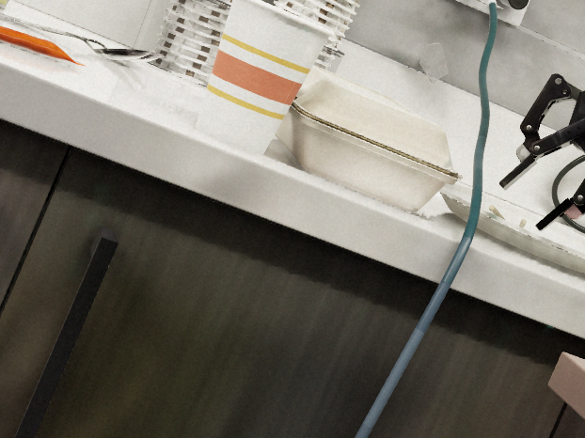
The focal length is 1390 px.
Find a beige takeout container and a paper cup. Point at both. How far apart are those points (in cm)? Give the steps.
Beige takeout container: pixel (389, 156), depth ≈ 112.7 cm
Paper cup: pixel (285, 42), depth ≈ 108.2 cm
Difference across the image ≈ 11.9 cm
Depth difference = 112.7 - 108.2 = 4.5 cm
Straight-line distance = sqrt(difference across the image^2 + depth difference^2) = sqrt(11.9^2 + 4.5^2) = 12.7 cm
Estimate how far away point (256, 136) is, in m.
1.10
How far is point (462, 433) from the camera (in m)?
1.17
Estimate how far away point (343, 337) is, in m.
1.12
